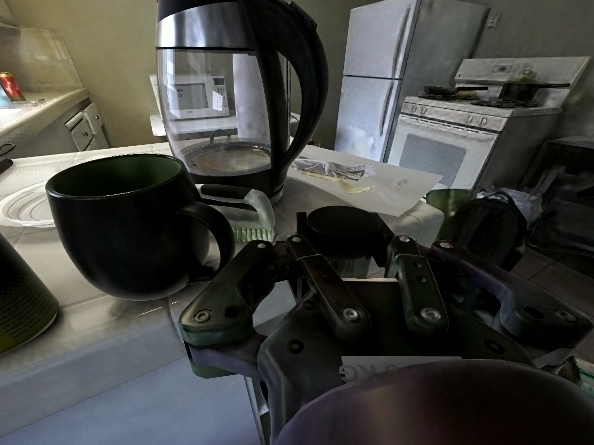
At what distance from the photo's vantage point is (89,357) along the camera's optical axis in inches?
6.88

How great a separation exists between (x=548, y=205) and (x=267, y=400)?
1994 millimetres

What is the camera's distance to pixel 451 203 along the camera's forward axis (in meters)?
1.63

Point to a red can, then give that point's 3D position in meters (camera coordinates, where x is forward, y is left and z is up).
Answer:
(9, 88), at (1.180, 1.445, 0.667)

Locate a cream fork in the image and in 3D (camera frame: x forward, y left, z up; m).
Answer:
(346, 187), at (0.397, -0.081, 0.057)

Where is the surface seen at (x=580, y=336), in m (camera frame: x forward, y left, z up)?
(0.077, -0.090, -0.037)

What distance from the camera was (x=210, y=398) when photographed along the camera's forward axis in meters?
0.30

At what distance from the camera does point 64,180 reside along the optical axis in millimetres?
172

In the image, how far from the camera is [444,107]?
1.68m

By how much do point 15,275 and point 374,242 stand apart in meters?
0.24

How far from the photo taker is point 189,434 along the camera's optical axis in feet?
1.07

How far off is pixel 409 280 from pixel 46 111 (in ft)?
5.27

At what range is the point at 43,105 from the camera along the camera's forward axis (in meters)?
1.10

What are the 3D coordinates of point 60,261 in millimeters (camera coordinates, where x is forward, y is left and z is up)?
(250, 255, -42)

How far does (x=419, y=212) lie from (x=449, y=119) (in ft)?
5.68

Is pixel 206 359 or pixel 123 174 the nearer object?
pixel 206 359

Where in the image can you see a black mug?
[115, 239]

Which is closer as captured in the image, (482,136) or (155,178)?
(155,178)

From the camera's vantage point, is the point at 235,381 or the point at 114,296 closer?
the point at 114,296

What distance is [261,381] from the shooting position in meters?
0.08
